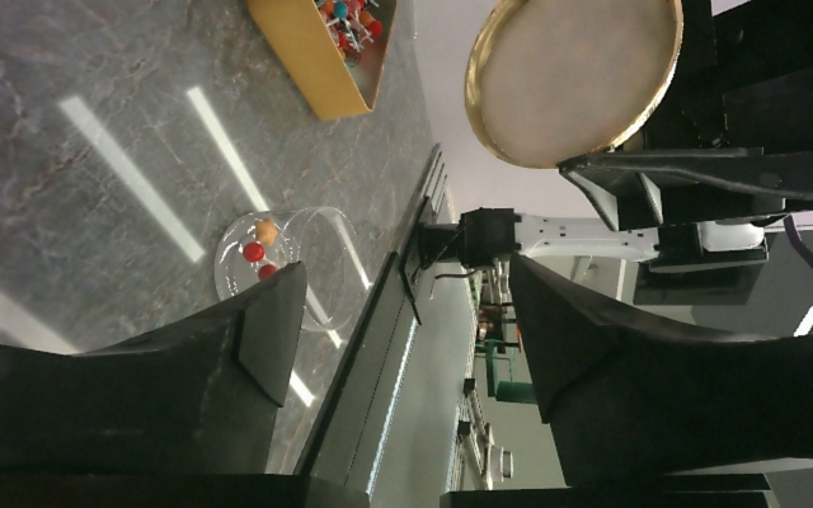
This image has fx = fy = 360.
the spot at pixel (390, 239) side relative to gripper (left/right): Left.
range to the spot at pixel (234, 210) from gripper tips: 149 mm.
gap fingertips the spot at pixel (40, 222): 145 mm.
